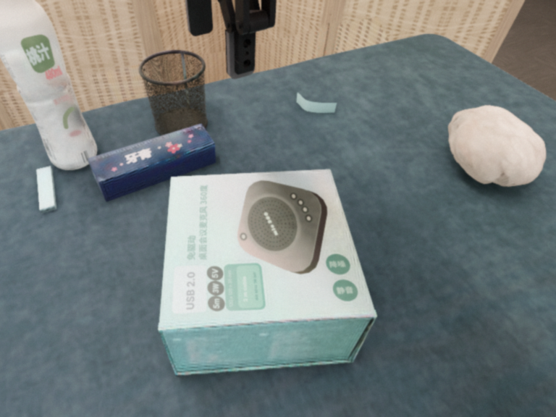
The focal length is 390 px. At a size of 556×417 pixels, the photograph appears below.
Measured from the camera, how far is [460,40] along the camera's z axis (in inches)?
46.02

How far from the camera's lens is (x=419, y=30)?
1.14 m

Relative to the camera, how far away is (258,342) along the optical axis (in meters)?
0.31

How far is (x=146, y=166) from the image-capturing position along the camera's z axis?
476mm

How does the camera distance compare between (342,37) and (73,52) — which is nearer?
(73,52)

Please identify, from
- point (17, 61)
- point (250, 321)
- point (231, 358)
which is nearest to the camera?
point (250, 321)

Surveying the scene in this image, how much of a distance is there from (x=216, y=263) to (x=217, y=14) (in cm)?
126.5

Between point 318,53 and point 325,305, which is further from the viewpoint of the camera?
point 318,53

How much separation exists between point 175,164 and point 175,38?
2.674 feet

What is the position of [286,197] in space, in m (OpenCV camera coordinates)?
(0.007, -0.010, 0.366)

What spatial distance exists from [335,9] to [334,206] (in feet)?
3.01

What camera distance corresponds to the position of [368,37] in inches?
45.47

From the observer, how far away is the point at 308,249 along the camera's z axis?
0.33 metres

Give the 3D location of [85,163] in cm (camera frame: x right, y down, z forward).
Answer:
(-26.7, -6.1, 50.9)

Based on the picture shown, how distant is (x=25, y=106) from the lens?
1115mm

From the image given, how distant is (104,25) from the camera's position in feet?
3.28

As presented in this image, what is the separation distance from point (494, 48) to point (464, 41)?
0.09 m
